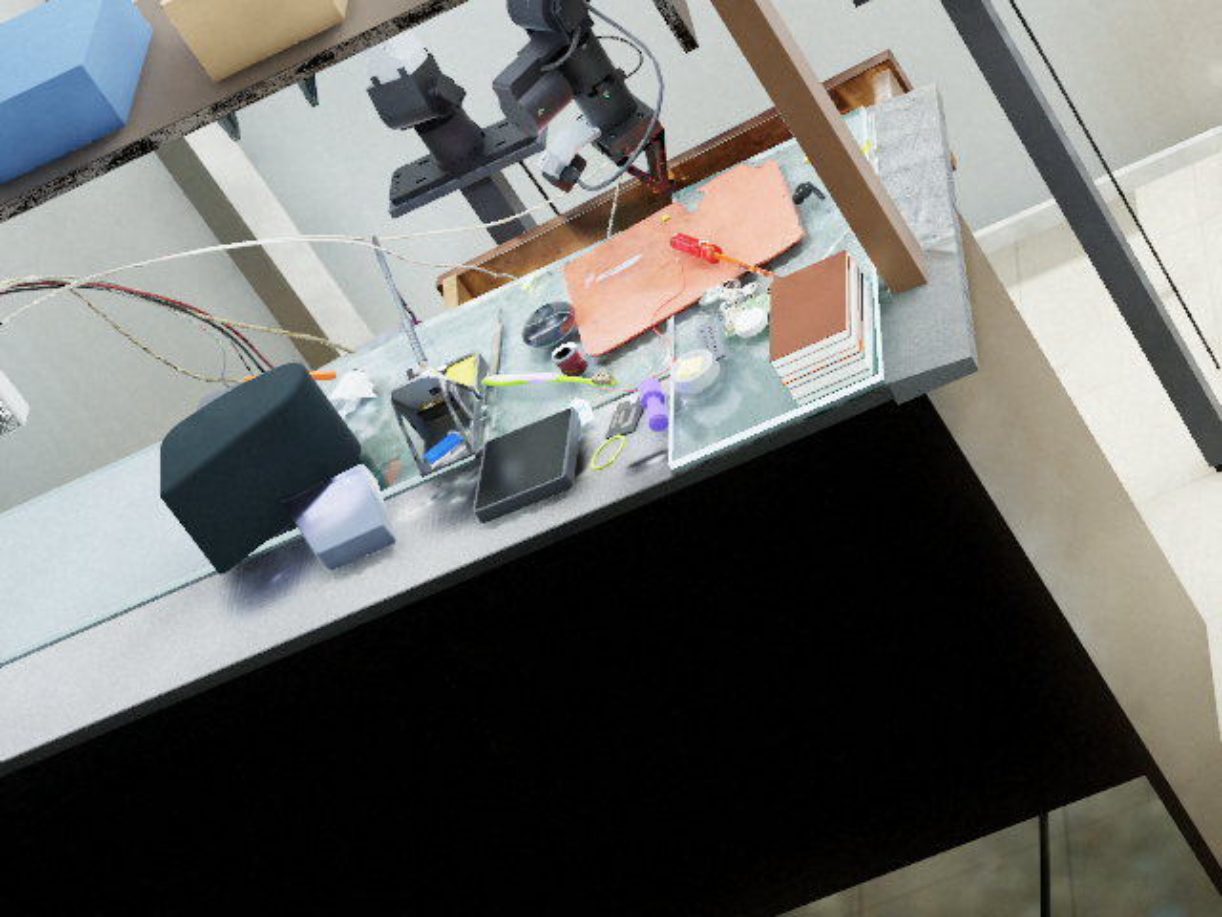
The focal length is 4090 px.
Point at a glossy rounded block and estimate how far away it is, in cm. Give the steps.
Pixel: (356, 520)
Endpoints: (305, 539), (383, 500)
Size in pixels = sqrt((383 - 305)**2 + (539 - 500)**2) = 87 px
Physical size ~ 9.3 cm
Distance = focal length * physical size / size in pixels = 4090 * 9.3 / 87 = 437.2 cm
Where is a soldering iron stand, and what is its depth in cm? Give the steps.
Pixel: (422, 392)
Endpoints: (432, 366), (469, 458)
Size in pixels = sqrt((469 - 432)**2 + (458 - 366)**2) = 99 px
Physical size ~ 11.1 cm
Distance = focal length * physical size / size in pixels = 4090 * 11.1 / 99 = 458.6 cm
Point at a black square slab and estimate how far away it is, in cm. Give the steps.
Pixel: (508, 486)
Endpoints: (477, 485), (578, 444)
Size in pixels = sqrt((578 - 477)**2 + (485 - 444)**2) = 109 px
Physical size ~ 11.6 cm
Distance = focal length * physical size / size in pixels = 4090 * 11.6 / 109 = 435.3 cm
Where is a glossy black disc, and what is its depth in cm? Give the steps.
Pixel: (541, 325)
Endpoints: (522, 337), (576, 311)
Size in pixels = sqrt((576 - 522)**2 + (337 - 311)**2) = 60 px
Physical size ~ 6.5 cm
Distance = focal length * physical size / size in pixels = 4090 * 6.5 / 60 = 443.1 cm
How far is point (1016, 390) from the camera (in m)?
4.447
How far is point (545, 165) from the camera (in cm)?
440.0
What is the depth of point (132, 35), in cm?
406.9
